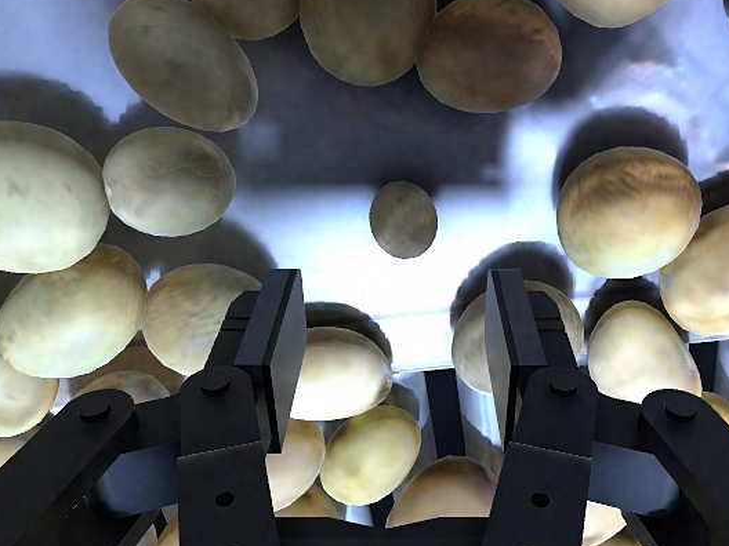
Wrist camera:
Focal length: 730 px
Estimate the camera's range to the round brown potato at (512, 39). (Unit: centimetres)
16.8
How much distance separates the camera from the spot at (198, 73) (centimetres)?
17.1
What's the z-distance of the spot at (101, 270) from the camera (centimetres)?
20.4
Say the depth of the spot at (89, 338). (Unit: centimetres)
20.3
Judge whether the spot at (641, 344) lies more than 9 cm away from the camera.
Yes
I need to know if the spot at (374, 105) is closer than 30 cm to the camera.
Yes
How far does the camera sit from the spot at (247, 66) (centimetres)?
18.1
